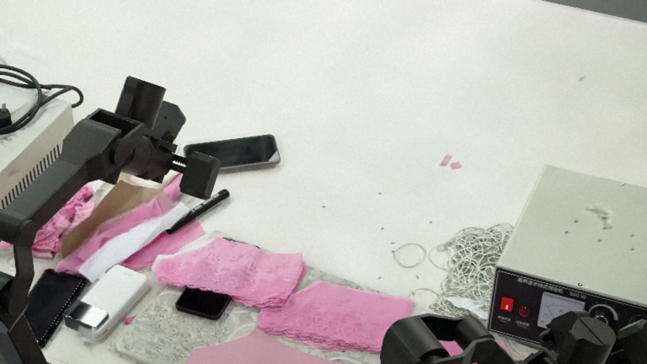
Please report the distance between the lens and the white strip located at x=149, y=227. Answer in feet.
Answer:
8.1 feet
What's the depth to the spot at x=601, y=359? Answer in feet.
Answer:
6.5 feet
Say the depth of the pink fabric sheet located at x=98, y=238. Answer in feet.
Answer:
8.1 feet
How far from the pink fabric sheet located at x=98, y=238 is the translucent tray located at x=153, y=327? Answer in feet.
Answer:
0.7 feet
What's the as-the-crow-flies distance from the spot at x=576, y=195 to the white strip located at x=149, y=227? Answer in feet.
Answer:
2.3 feet
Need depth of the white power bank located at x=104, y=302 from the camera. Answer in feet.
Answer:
7.7 feet
